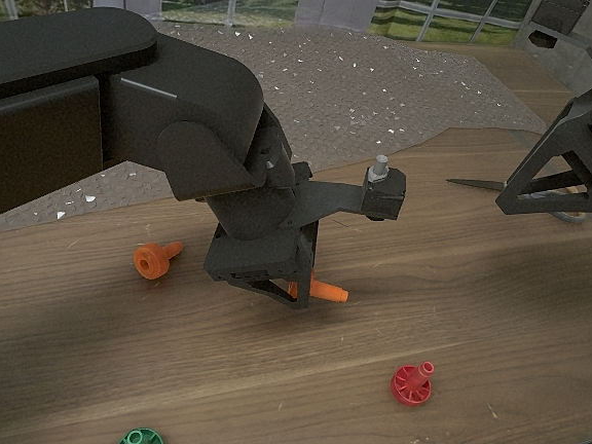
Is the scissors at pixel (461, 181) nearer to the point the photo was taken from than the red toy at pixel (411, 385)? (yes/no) No
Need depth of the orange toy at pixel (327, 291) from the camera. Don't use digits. Three hundred seventy-seven millimetres
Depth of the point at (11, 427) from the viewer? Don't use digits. Three hundred twenty-five millimetres
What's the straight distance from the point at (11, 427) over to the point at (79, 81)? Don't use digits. Two hundred sixty-nine millimetres
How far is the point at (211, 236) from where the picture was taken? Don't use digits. Four hundred seventy-six millimetres
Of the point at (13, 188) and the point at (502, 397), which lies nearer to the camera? The point at (13, 188)
